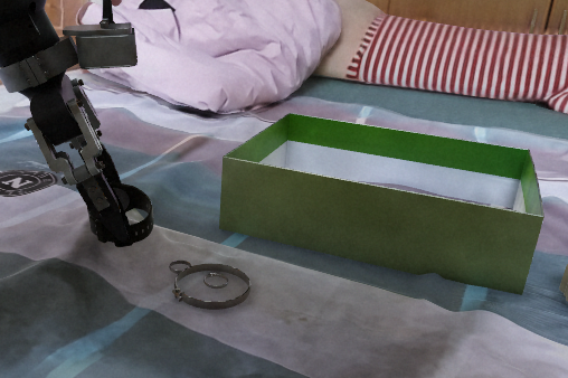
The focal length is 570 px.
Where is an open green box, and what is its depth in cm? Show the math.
Location: (286, 201)
Edge pixels: (222, 163), (542, 225)
Apparent size = √((542 − 222)² + (225 − 163)²) = 326 px
Actual size ≈ 26.8 cm
Depth = focal length × actual size ÷ apparent size = 570 × 26.8 ÷ 326 = 46.9 cm
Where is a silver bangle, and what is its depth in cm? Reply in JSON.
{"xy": [220, 305], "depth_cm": 42.1}
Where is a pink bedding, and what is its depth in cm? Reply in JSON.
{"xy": [253, 17], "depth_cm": 105.9}
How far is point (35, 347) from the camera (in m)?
0.360
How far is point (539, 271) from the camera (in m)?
0.509
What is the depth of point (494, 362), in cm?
37.0
